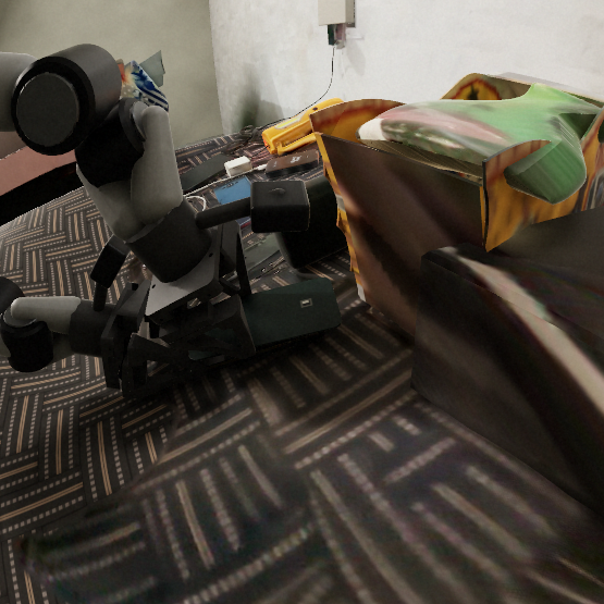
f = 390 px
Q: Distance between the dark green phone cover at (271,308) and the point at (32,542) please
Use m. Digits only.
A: 0.311
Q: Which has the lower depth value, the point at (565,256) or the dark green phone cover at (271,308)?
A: point at (565,256)
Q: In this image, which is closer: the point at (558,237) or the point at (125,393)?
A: point at (558,237)
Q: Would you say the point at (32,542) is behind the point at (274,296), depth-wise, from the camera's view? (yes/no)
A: No
